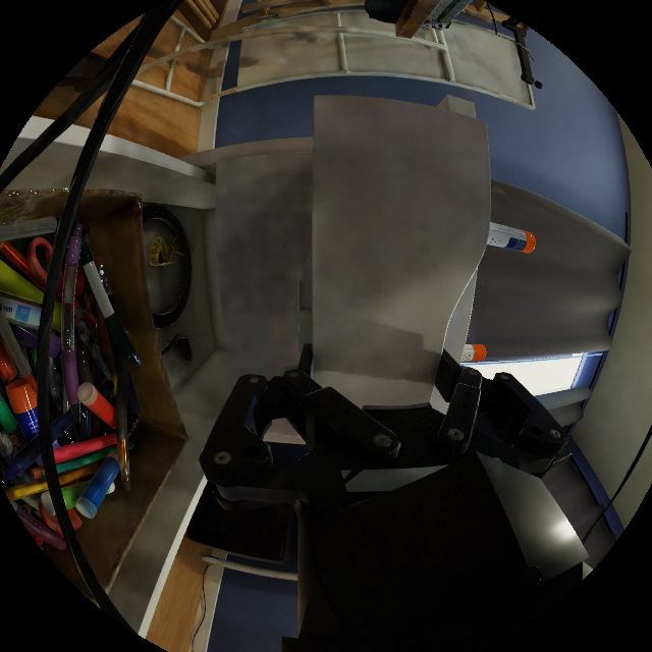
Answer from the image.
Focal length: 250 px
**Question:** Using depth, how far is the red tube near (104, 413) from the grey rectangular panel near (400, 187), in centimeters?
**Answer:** About 25 centimetres.

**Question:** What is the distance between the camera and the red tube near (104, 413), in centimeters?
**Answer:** About 13 centimetres.

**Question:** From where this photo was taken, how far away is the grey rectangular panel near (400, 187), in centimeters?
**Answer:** About 11 centimetres.

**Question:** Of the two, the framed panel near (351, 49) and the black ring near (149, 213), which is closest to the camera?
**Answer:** The black ring.

